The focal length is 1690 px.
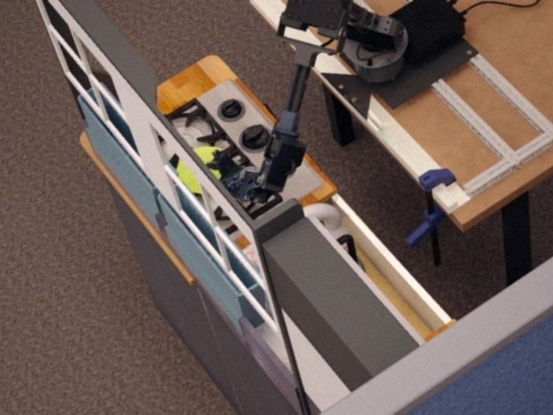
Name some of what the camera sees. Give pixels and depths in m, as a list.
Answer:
- stove knob (253, 133): 2.862 m

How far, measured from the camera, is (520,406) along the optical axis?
5.993 ft

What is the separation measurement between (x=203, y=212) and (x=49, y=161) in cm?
129.0

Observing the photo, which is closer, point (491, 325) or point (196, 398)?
point (491, 325)

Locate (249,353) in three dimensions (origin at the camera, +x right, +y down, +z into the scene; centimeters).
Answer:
(-4.3, 23.3, 270.3)

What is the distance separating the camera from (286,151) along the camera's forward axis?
8.563ft

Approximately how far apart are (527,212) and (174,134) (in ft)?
2.75

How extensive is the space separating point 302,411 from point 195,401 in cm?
70.5

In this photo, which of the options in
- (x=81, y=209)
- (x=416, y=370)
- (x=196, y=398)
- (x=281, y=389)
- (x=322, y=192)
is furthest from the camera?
(x=81, y=209)

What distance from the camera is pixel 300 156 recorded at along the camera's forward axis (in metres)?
2.62

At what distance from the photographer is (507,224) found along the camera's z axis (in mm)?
2900

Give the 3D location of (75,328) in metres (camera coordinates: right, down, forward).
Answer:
(-0.401, 0.240, 3.369)

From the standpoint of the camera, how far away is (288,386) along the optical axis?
8.332ft

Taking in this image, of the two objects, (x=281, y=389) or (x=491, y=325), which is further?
(x=281, y=389)

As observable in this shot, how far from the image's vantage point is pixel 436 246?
113.98 inches

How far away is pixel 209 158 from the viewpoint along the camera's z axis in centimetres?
284.0

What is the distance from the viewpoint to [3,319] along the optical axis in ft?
11.18

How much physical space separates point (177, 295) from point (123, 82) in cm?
75.0
